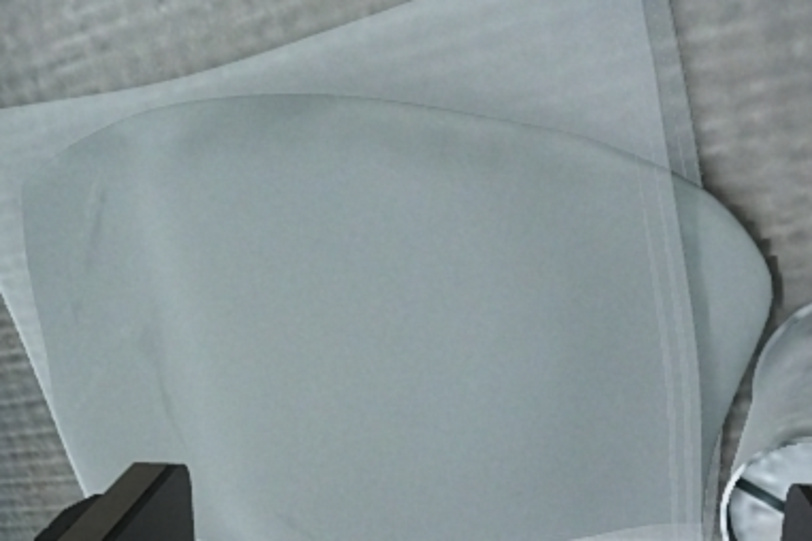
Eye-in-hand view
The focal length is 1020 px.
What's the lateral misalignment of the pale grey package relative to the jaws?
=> 5.2 cm left
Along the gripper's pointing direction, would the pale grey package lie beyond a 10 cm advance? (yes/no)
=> Yes
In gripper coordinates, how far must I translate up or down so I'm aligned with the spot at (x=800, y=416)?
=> 1.4 cm down
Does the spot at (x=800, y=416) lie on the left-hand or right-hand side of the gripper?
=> Right
